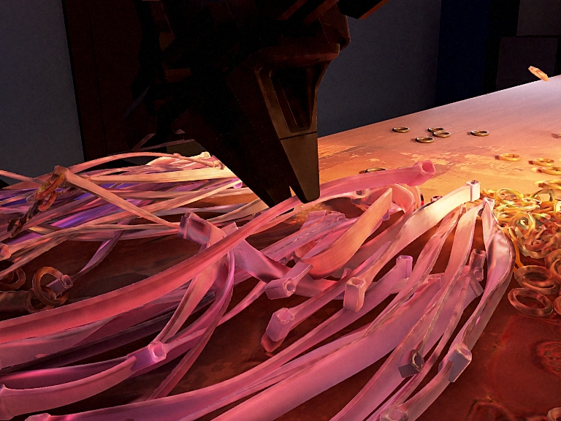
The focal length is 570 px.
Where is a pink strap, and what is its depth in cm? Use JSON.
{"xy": [125, 300], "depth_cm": 22.9}
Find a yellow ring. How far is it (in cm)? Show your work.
Pixel: (500, 199)
Edge pixels: (493, 196), (523, 196)
Size in the image = 523 - 493 = 30 px
Actual size ≈ 2.9 cm
Distance = focal length · actual size / size in the image = 570 · 2.9 / 30 = 55.1 cm
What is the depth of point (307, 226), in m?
0.47
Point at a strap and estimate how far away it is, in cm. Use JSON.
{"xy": [69, 395], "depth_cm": 28.4}
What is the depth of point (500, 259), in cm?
42.6
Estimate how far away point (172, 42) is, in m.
0.30
